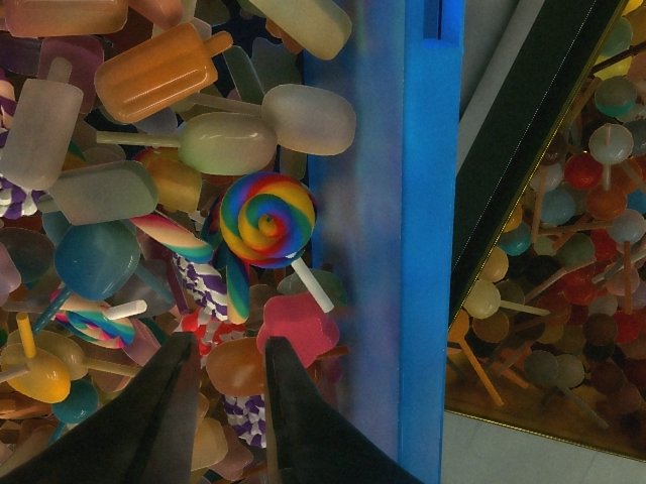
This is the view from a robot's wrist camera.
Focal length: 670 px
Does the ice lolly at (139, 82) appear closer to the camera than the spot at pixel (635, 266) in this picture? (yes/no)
Yes.
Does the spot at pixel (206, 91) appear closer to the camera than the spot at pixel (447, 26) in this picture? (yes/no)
No.
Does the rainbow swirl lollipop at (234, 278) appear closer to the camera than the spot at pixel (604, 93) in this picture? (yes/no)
Yes.
